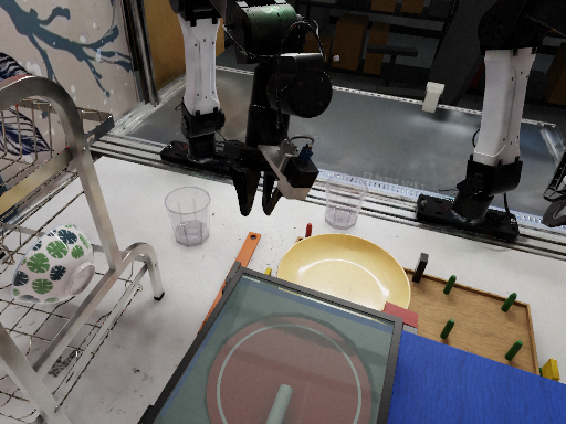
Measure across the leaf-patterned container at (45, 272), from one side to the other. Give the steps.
Real span ≈ 9.5 cm
Endpoints: (30, 247), (77, 294)
Span in pixels = sqrt((77 - 30)^2 + (294 - 247)^2) = 66 px
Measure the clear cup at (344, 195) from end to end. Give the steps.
Real span ≈ 11.4 cm
Endpoints: (340, 229), (348, 174)
Span in pixels = sqrt((348 - 340)^2 + (229 - 174)^2) = 56 px
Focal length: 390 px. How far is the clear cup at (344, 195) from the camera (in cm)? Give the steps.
Depth = focal length * real span / span in pixels = 390 * 11.4 / 56 = 79.4 cm
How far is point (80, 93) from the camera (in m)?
0.95
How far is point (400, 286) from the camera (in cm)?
59.8
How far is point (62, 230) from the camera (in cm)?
54.0
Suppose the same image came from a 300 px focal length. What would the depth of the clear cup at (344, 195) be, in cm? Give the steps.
Depth = focal length * real span / span in pixels = 300 * 11.4 / 56 = 61.1 cm
